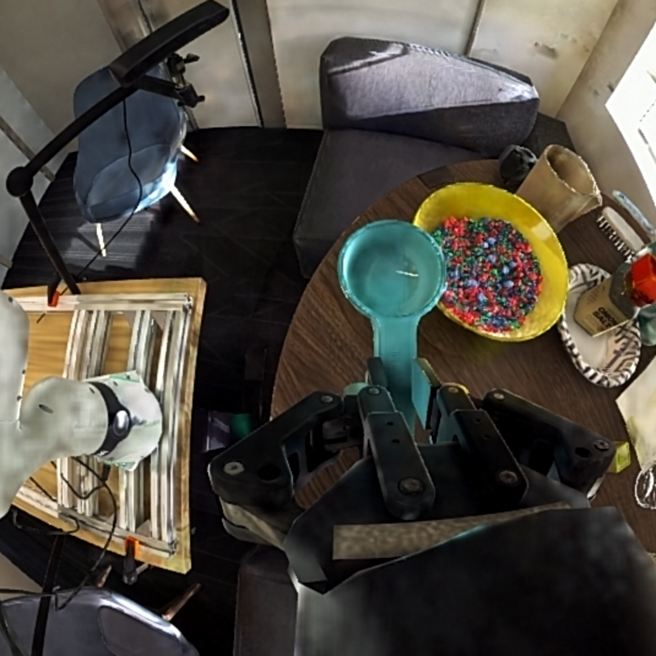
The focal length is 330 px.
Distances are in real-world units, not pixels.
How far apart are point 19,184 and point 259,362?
1.07 metres

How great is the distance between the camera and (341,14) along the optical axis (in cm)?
100.1

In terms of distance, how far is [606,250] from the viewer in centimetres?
35.6

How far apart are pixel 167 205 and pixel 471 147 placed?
1626 mm

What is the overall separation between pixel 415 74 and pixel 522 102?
0.46m

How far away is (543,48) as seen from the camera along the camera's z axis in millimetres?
877

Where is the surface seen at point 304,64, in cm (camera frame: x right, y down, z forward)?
(-12.5, -136.3, 131.1)

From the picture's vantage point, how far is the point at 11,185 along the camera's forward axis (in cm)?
25.6

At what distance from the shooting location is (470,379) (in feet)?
1.03

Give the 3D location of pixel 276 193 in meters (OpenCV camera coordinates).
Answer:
(-0.274, -0.716, 1.628)

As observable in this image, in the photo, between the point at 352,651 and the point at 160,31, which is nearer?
the point at 352,651

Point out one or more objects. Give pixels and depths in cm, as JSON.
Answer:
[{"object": "blue scoop", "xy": [370, 275], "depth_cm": 21.0}, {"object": "gray chair", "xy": [140, 638], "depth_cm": 70.5}, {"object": "yellow bowl", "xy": [553, 264], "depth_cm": 29.0}, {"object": "spice bottle", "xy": [614, 309], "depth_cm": 25.7}]

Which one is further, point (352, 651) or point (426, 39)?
point (426, 39)

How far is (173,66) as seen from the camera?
297 mm

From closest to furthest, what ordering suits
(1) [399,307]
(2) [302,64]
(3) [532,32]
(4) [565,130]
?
1. (1) [399,307]
2. (3) [532,32]
3. (4) [565,130]
4. (2) [302,64]

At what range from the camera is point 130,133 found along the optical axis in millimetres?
1357

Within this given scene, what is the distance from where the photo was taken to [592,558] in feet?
0.08

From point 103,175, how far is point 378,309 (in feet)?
6.18
